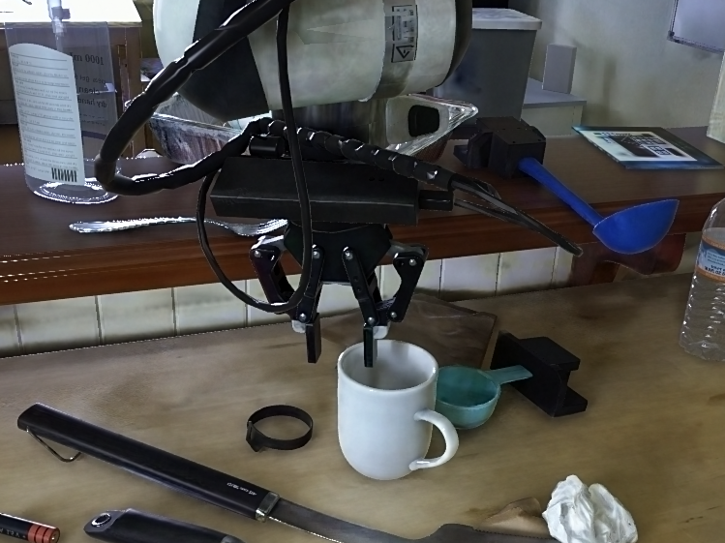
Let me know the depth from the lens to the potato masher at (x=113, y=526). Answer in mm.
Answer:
roughly 622 mm
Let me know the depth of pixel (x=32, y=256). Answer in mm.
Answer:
roughly 719 mm
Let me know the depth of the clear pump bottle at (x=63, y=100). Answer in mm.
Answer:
roughly 780 mm
